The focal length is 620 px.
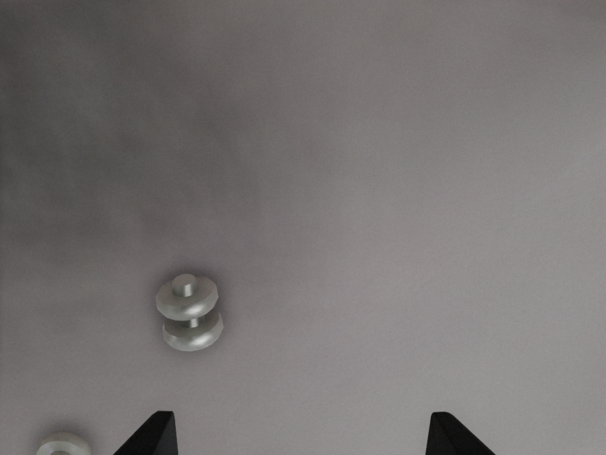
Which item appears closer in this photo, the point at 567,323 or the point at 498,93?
the point at 498,93

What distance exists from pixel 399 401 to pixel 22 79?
11.5 cm

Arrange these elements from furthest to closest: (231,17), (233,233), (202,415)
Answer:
(202,415), (233,233), (231,17)

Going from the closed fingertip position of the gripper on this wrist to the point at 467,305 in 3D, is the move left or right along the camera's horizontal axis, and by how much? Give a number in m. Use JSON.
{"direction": "right", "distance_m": 0.039}

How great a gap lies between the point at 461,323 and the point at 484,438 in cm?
4.0

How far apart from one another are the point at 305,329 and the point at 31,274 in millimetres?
63

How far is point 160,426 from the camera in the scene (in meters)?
0.094

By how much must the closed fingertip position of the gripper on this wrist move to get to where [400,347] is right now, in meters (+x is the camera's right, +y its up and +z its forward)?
(0.024, 0.007, 0.045)

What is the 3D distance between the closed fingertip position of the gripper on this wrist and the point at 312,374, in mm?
48

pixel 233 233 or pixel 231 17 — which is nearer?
pixel 231 17

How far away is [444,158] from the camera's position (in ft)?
0.422

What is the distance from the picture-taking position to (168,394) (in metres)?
0.154

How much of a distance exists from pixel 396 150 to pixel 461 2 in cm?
3.0

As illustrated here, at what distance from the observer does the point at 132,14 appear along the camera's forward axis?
113mm

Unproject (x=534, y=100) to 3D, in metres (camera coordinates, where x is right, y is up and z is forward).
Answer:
(0.046, 0.025, 0.124)

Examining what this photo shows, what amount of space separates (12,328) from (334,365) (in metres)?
0.076

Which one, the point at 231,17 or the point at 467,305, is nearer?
the point at 231,17

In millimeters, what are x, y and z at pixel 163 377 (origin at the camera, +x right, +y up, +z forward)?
(-34, -37, 152)

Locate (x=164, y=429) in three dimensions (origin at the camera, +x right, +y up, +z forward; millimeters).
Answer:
(-21, -31, 94)

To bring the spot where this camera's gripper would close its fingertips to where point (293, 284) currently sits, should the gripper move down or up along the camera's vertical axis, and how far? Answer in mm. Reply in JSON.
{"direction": "up", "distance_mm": 23}

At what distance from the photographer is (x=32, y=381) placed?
0.150 meters

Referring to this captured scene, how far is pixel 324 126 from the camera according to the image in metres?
0.124

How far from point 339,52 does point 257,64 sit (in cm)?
1.6

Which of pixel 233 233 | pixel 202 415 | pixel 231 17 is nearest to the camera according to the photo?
pixel 231 17

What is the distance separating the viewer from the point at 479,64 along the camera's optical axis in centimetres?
12.0

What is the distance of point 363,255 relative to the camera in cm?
13.8

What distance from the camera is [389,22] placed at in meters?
0.116
